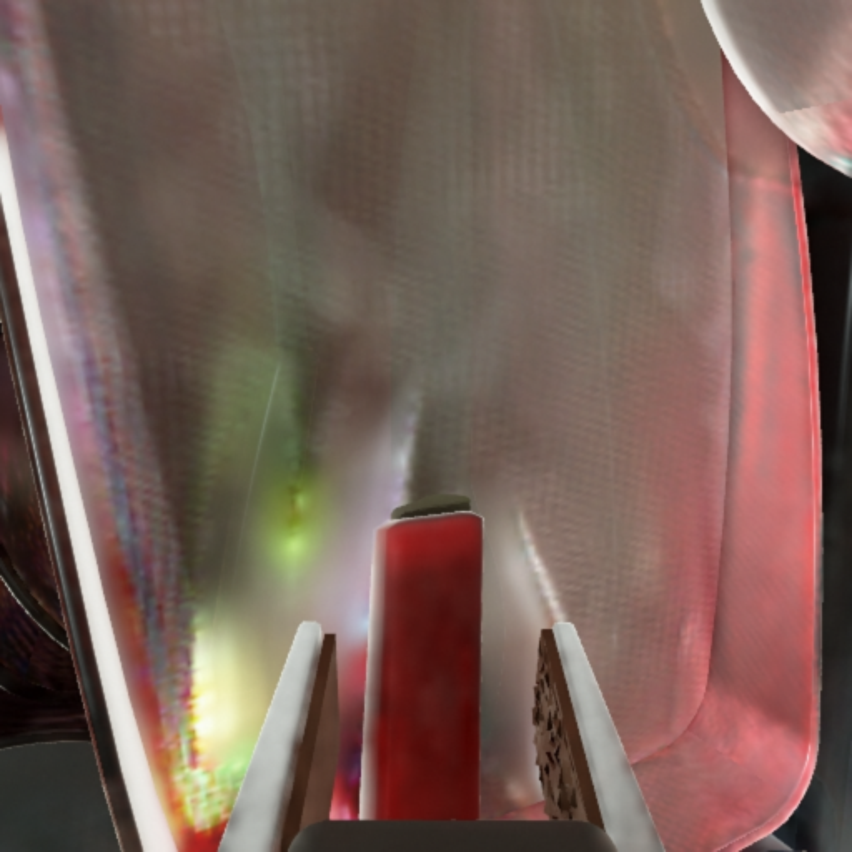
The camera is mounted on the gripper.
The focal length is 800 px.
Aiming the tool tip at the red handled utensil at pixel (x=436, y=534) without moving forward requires 0 inches right and 1 inch up.
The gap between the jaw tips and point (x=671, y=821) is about 3 inches.
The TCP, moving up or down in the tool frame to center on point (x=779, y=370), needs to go 2 inches up.
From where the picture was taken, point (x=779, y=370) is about 7 inches away.
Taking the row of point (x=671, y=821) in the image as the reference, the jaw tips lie above it.
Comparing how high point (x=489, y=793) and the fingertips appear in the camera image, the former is lower.
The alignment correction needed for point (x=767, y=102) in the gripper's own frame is 2 inches right and 4 inches up.
